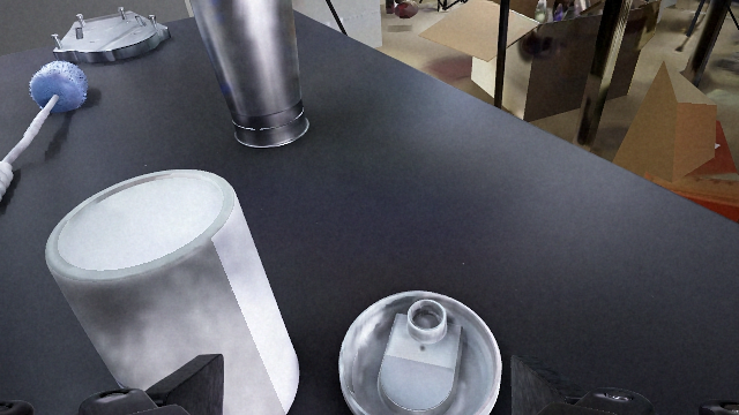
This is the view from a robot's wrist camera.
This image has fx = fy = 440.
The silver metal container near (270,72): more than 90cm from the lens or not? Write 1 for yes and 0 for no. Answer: 0
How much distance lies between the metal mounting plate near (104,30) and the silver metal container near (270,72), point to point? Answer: Roughly 60.9cm.
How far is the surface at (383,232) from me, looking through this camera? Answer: Roughly 34.6cm.
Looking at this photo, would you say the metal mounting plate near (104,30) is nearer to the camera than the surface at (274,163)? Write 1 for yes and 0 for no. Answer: 0
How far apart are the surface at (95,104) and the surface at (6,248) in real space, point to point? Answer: Roughly 30.0cm.
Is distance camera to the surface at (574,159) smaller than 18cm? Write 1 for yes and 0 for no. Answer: 0
